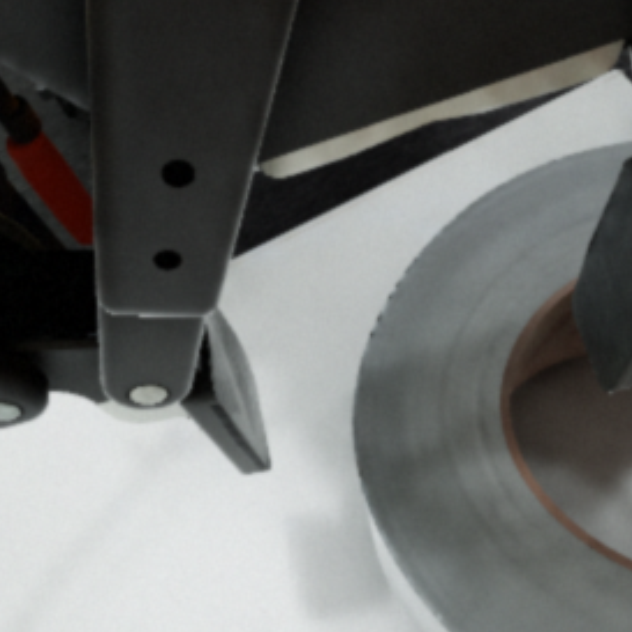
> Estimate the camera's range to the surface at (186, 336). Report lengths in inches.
It's 2.7 inches away.
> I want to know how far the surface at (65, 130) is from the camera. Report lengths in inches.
Approximately 56.6 inches.
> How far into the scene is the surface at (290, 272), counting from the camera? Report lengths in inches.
Its depth is about 9.1 inches.
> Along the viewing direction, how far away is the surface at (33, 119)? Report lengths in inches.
I'd say 12.8 inches.
